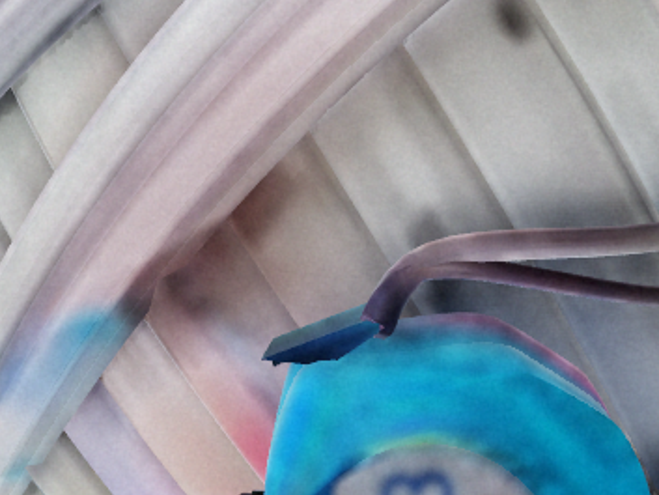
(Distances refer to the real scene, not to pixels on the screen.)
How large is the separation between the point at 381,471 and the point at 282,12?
7.0cm

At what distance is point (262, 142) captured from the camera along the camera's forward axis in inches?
4.28

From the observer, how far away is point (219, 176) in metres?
0.11

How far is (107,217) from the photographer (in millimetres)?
110

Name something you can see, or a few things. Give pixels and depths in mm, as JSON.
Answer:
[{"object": "pinkish wood strip", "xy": [348, 0], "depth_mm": 96}]

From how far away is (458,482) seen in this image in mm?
72

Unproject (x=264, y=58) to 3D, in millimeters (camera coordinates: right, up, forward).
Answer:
(-11, 30, 99)

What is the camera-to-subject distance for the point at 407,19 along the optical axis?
0.331ft

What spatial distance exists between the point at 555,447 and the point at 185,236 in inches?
3.00

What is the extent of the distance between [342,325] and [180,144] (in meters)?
0.05

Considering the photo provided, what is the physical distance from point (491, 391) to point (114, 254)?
7.4 centimetres

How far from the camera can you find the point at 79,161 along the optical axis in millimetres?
106

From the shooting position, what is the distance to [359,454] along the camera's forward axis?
0.229 ft

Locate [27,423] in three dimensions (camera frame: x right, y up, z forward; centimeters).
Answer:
(-7.0, -3.6, 12.9)

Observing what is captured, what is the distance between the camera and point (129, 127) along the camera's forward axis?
0.11 metres
